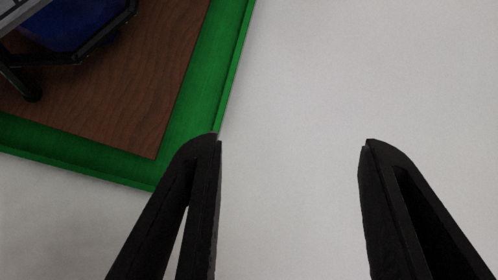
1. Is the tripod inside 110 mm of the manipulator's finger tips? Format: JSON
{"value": false}
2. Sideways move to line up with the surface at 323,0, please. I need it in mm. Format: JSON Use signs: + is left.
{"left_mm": -29}
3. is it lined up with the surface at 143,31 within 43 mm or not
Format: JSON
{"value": false}
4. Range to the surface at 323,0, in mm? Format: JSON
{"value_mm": 331}
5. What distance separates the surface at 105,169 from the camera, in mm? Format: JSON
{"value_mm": 312}
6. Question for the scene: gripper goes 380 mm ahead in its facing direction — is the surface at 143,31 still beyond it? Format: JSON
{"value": false}
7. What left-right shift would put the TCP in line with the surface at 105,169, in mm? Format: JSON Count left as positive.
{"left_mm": 92}
